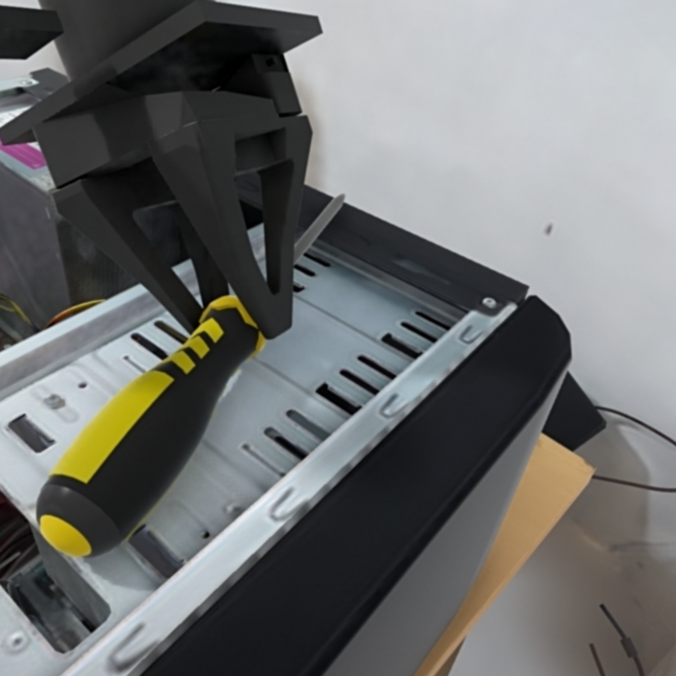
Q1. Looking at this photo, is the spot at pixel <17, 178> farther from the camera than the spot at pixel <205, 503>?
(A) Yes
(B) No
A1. A

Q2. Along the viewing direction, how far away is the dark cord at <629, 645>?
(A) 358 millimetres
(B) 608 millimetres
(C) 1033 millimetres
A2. A

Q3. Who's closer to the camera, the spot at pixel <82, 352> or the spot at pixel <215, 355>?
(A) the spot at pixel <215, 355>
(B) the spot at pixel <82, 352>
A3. A

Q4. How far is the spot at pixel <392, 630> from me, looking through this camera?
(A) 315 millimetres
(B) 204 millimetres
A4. B

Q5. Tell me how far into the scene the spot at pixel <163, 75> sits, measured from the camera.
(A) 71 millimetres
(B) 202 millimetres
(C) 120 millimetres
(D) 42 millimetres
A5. B

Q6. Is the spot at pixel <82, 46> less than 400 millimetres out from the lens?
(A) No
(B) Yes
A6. B

